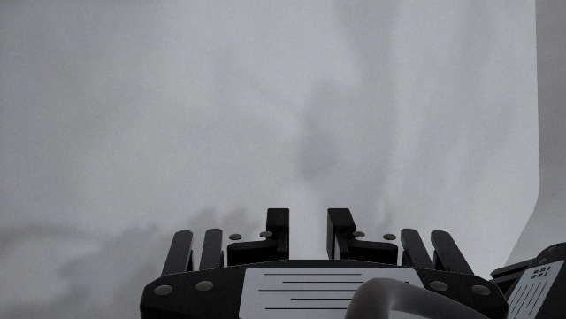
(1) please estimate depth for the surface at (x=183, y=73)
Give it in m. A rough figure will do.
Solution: 0.21 metres
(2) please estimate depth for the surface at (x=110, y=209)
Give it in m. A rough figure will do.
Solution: 0.19 metres
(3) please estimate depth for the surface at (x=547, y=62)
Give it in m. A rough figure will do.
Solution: 0.91 metres
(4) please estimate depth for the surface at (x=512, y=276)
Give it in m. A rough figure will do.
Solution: 0.27 metres
